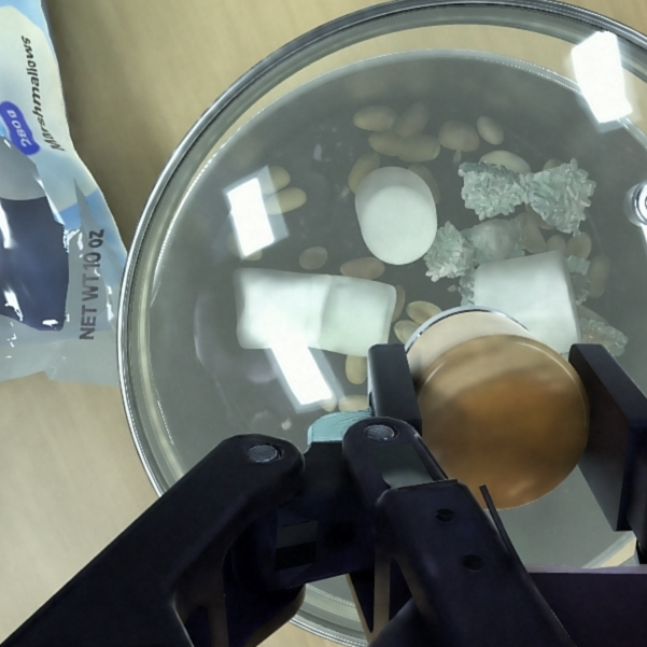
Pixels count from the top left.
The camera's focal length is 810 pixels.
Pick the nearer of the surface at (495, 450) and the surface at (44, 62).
the surface at (495, 450)

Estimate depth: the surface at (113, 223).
0.266 metres

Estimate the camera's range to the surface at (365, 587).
0.127 metres

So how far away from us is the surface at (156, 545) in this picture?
0.100 metres

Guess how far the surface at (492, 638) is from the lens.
0.079 metres

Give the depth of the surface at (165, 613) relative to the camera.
0.090 metres

